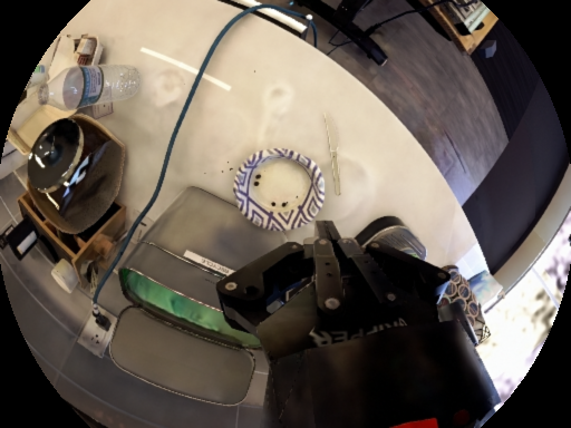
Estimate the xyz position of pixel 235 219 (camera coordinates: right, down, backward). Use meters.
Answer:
(-0.088, 0.009, -0.345)

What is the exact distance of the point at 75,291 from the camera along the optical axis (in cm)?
25.3

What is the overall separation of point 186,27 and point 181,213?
31.6 centimetres

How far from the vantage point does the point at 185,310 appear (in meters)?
0.279

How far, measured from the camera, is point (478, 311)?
320 mm

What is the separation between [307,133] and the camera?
0.301 meters

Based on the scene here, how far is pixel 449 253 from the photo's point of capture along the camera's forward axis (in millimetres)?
451

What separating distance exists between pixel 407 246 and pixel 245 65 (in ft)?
1.515

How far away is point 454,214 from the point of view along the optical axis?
1.236ft

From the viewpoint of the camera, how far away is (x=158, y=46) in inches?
8.07

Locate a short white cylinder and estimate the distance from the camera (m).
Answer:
(68, 274), 0.215 m

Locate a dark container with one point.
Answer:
(100, 182)

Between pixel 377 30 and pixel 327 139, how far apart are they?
44.72 inches

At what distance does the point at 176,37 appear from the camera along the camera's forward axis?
20.1 cm

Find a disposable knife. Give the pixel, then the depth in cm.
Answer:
(335, 146), 31.0 cm

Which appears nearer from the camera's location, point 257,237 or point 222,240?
point 222,240

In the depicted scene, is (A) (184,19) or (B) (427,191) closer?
(A) (184,19)

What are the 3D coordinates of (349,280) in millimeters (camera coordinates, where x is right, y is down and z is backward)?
(32, 33, -93)

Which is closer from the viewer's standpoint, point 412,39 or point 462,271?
point 462,271

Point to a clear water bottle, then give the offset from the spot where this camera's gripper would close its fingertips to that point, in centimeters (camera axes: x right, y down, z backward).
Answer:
(110, 89), offset (-29.4, -20.2, -0.5)

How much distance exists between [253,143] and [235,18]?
8.33 inches
